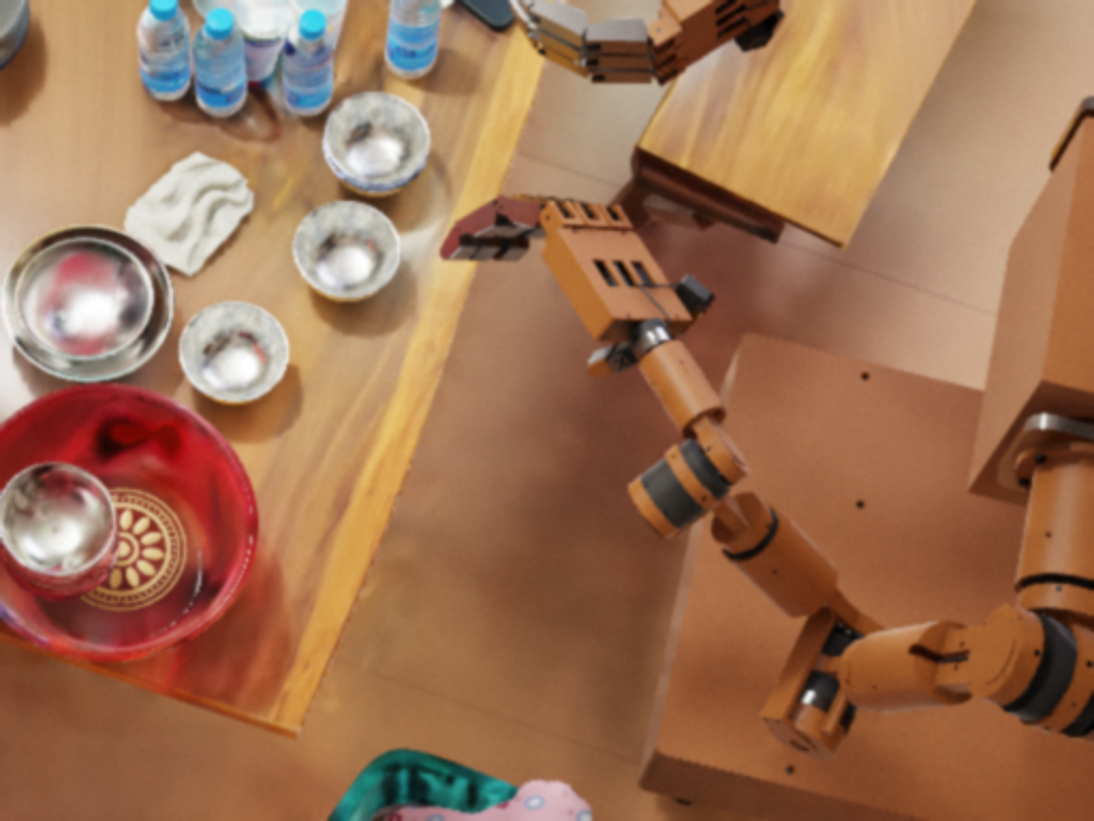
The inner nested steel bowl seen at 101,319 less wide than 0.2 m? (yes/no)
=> yes
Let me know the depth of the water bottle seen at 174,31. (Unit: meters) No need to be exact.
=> 3.4 m
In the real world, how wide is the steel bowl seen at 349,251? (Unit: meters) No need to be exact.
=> 0.1 m
